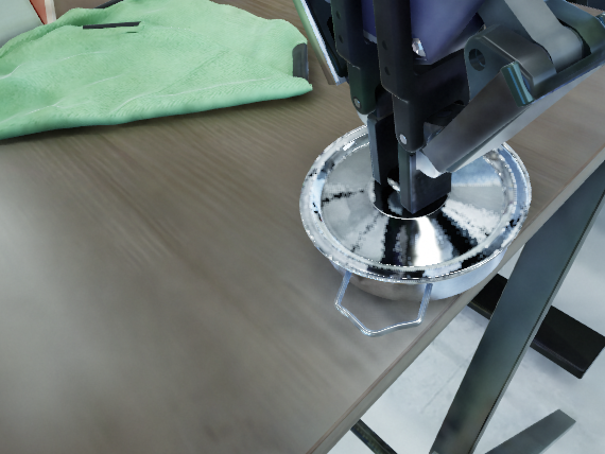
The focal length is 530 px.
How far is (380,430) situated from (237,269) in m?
0.725

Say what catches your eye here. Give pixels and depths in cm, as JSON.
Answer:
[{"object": "green cloth", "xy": [236, 57], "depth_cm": 38.1}]

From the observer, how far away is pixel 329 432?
0.205 m

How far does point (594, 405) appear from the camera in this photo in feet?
2.828

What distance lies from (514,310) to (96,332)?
283 mm

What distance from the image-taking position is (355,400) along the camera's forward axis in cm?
21.1

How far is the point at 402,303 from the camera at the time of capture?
235 millimetres

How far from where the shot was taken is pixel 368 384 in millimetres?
214

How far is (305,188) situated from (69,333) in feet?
0.442

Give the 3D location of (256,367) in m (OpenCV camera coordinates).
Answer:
(-0.020, 0.061, 0.228)

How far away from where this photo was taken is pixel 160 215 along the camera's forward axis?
0.979 feet

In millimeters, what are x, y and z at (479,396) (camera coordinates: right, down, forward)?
(141, 135, 424)

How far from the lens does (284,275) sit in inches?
10.10

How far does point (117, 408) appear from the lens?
0.227m

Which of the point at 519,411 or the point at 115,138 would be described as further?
the point at 519,411

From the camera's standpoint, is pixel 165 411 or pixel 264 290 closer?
pixel 165 411

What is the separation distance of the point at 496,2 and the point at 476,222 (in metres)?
0.107

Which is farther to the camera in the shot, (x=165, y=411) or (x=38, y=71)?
(x=38, y=71)
